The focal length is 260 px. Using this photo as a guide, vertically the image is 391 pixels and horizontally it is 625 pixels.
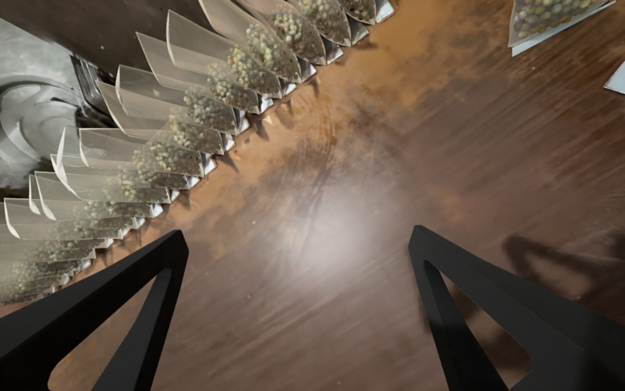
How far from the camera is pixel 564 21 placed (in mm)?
227

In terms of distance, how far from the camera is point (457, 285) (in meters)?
0.082

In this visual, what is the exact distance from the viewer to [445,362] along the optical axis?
3.60 inches

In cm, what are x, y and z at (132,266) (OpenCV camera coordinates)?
(-5.5, 2.1, 7.8)

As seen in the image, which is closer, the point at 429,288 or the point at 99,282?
the point at 99,282

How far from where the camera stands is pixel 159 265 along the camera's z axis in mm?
92

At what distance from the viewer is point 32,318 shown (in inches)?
2.20

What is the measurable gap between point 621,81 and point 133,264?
0.358 m

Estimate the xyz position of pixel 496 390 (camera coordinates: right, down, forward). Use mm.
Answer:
(59, 62, 82)

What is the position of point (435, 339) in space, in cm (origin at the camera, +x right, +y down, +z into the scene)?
(4.6, 5.4, 9.7)

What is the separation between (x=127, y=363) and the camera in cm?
8.4

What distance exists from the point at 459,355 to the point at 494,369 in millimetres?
11

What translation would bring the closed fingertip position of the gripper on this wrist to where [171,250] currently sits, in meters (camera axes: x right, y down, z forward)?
(-0.049, 0.003, -0.014)

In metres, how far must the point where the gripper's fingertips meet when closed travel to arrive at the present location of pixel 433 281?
0.056

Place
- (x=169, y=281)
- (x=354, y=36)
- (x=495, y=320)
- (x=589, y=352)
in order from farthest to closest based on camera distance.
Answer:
(x=354, y=36) > (x=169, y=281) > (x=495, y=320) > (x=589, y=352)

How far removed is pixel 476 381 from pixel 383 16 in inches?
14.13

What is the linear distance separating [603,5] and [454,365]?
1.116 feet

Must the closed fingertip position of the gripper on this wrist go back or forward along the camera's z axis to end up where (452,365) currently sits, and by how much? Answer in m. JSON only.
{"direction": "back", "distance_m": 0.027}

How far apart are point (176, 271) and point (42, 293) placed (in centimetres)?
63.5

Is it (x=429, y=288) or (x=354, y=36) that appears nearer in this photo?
(x=429, y=288)

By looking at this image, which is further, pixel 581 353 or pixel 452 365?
pixel 452 365

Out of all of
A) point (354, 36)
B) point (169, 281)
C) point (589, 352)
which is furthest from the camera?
point (354, 36)

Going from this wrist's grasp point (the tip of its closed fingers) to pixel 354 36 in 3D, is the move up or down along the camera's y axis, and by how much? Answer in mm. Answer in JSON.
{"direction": "up", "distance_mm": 217}

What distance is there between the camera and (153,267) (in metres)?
0.089

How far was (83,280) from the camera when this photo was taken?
70 millimetres

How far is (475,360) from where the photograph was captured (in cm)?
8.7

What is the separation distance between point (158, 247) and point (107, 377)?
4.2 cm
